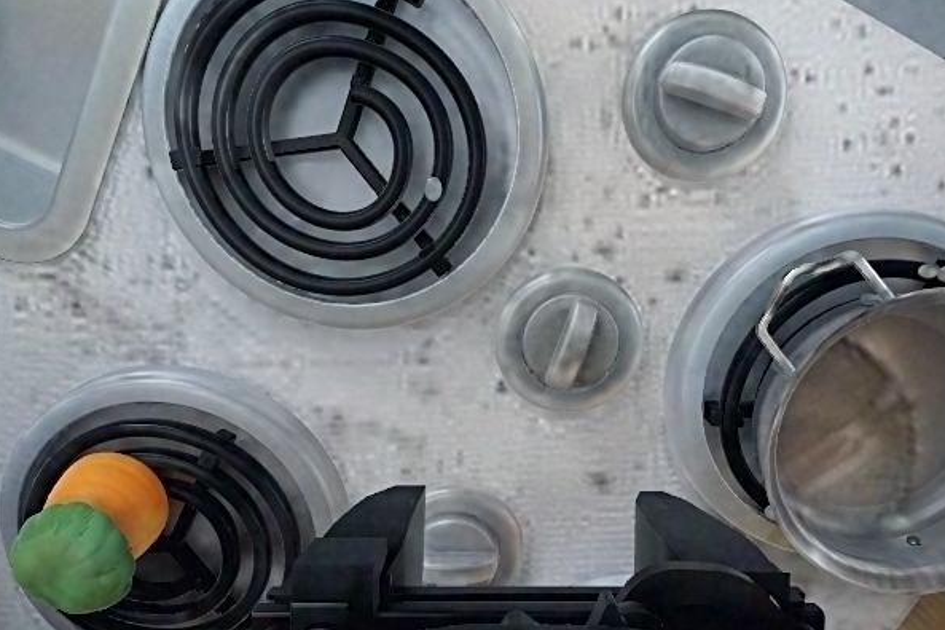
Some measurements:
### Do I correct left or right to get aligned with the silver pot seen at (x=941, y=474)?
right

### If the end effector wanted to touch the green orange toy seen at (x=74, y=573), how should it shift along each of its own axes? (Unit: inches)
left by 5.2 in, down by 0.8 in, forward by 0.9 in

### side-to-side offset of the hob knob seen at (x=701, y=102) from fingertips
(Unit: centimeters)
right by 5.8 cm

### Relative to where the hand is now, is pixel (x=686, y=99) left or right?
right

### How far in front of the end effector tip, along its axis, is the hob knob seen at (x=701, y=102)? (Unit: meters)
approx. 0.050 m

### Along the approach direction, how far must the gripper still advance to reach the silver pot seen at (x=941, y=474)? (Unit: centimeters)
approx. 6.4 cm

